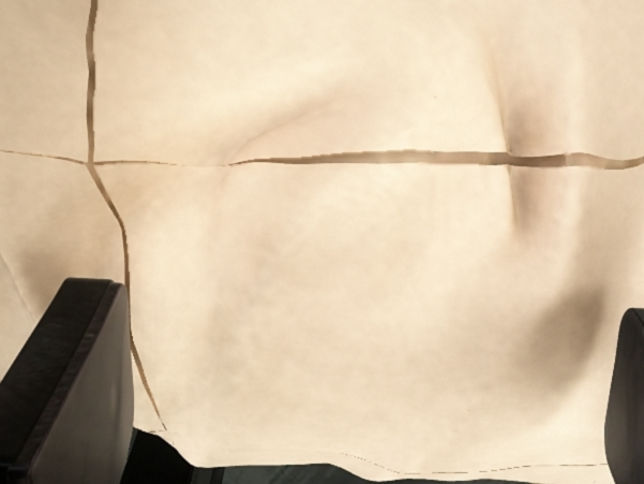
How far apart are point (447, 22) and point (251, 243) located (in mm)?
37

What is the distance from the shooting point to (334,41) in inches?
4.38

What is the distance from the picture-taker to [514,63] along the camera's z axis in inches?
4.22

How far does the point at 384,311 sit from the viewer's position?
0.113 meters

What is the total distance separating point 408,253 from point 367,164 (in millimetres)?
13

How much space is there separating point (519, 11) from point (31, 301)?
0.253 feet

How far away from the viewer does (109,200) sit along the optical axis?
4.72 inches

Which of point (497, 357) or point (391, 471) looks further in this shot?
point (391, 471)

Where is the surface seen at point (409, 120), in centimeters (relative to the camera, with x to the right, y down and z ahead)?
(1.0, -1.4, 10.2)

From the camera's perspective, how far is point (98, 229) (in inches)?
4.75

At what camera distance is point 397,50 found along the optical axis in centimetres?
10.7

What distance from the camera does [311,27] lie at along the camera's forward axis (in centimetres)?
11.4

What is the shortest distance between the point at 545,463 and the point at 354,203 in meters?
0.061

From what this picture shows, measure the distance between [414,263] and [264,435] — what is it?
0.043 metres

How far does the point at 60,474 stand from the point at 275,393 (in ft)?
0.165

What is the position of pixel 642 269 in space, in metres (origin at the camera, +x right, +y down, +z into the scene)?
(0.043, 0.004, 0.116)

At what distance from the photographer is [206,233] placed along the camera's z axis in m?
0.119

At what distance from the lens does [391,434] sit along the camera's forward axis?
12.9cm

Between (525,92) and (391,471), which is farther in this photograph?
(391,471)

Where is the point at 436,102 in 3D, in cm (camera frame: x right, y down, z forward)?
(1.4, -1.7, 10.3)
